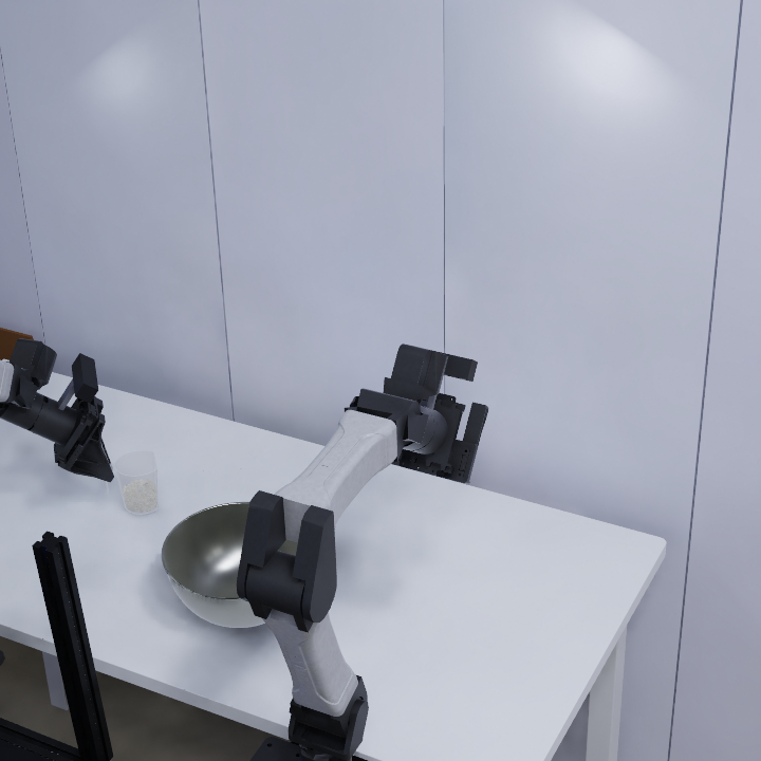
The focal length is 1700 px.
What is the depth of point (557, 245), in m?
2.353
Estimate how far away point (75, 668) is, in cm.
206.4
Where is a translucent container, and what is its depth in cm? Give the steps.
Position in the image: (138, 500)
Edge pixels: (129, 452), (149, 512)
Size in the image = √((149 − 129)² + (512 − 452)²) = 63 px
Physical size ≈ 9.7 cm
Distance from the camera = focal length × physical size / size in the image = 1700 × 9.7 / 63 = 261.7 cm
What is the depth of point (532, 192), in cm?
233.3
